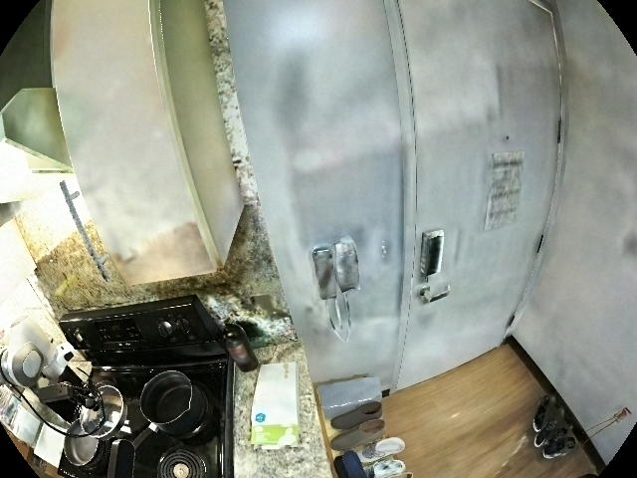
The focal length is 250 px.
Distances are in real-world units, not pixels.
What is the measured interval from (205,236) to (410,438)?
1.582m

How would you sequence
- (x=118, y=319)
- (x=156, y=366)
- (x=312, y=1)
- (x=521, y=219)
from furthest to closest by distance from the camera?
(x=521, y=219), (x=156, y=366), (x=118, y=319), (x=312, y=1)

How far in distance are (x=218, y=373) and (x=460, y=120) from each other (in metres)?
1.209

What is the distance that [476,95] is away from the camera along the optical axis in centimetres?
65.1

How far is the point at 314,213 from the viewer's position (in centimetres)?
76.1

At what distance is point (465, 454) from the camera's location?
90.8 cm

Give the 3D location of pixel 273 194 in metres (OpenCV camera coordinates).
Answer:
(-0.130, -0.128, 0.713)

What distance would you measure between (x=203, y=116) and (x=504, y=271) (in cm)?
142.4

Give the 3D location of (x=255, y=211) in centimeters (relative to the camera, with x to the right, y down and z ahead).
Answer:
(-17.2, -7.4, 67.1)

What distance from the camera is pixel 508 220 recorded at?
0.911 metres

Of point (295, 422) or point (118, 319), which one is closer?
point (295, 422)

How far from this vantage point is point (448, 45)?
1.848 feet

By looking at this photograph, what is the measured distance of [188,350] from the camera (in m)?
0.792

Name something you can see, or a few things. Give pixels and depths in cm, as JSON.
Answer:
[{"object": "dark bottle", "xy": [243, 360], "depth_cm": 78.7}, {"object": "brown shoe", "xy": [346, 437], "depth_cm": 79.6}, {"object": "door", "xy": [491, 95], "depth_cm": 65.4}, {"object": "blue-grey package", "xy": [330, 399], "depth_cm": 92.5}, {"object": "black pot", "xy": [173, 408], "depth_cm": 61.3}]

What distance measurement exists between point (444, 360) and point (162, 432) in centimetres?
155.6

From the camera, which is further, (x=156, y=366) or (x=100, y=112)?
(x=156, y=366)

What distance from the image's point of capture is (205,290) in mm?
761

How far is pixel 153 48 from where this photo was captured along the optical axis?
0.697ft
